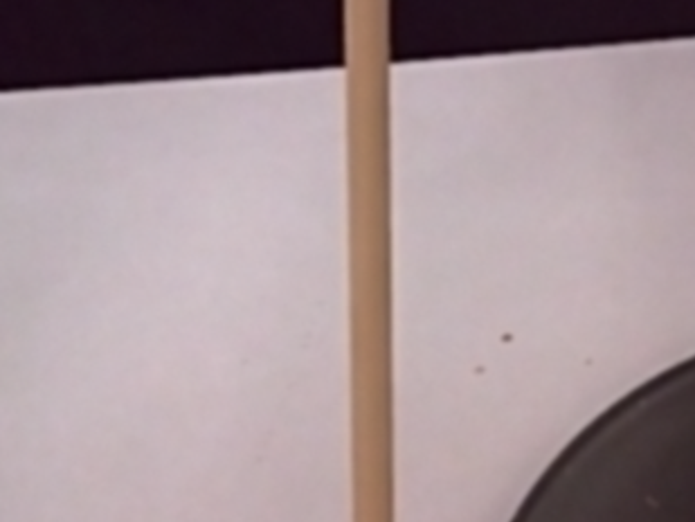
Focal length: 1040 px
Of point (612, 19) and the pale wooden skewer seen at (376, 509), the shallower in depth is the pale wooden skewer seen at (376, 509).
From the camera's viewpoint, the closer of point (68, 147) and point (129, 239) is point (129, 239).
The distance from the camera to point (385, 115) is 64 mm.
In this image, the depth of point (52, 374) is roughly 338 mm.
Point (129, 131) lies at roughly 462 mm from the camera.
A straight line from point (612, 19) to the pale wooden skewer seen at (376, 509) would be 1349 mm long.
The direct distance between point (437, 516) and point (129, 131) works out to 262 mm.
